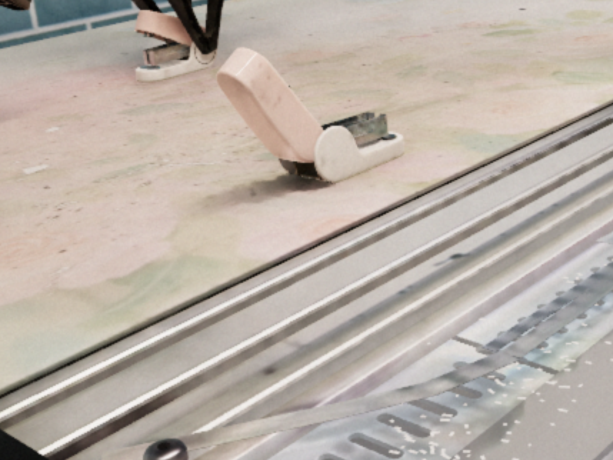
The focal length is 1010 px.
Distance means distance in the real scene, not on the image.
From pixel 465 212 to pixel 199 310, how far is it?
0.390 ft

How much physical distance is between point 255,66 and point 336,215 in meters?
0.072

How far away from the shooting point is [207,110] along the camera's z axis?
0.651m

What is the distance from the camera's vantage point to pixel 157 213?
46.5 centimetres

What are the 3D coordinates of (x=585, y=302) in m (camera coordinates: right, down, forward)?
(0.088, 0.023, 0.315)

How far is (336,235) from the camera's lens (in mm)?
410

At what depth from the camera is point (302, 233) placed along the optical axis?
1.360 ft

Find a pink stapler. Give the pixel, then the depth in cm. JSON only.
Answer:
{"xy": [170, 62], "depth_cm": 78.3}

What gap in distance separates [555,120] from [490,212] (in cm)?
13.6

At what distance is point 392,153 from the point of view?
0.491m

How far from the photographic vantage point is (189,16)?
76.3 centimetres

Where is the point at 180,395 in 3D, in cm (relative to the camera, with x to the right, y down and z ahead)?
(-3.7, 4.8, 31.7)

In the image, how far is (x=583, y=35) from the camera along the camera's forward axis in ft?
2.405

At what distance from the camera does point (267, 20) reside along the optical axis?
1006 millimetres
